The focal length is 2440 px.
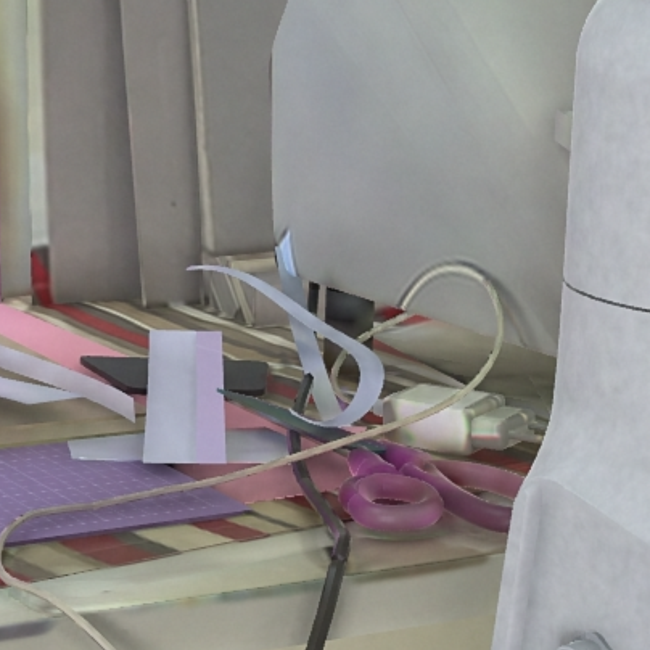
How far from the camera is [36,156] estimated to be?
1413mm

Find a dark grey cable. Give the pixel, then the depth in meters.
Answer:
(340, 547), 0.930 meters

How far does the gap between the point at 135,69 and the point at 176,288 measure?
0.129 meters

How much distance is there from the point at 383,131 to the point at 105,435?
0.689 ft

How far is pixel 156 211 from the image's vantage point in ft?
4.678

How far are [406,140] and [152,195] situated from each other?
11.08 inches

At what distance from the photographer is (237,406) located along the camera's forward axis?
3.929 ft

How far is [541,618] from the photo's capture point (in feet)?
2.396

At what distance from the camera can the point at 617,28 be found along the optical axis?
0.709m

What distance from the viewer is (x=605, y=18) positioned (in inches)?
28.25

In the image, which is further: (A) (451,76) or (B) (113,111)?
(B) (113,111)

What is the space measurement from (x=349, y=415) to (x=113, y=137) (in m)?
0.398

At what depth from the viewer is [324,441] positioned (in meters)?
1.078

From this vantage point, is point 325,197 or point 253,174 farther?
point 253,174

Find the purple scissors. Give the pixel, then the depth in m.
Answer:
(419, 477), 1.034 m

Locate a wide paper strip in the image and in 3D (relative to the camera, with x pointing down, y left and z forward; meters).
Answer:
(184, 430), at (0.047, 0.063, 1.099)

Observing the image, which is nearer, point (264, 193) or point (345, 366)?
point (345, 366)

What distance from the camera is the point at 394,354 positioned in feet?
4.352

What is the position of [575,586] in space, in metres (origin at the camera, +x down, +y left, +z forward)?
(0.077, -0.074, 0.717)

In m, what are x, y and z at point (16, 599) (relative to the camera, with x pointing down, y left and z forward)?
(0.101, 0.113, 0.894)
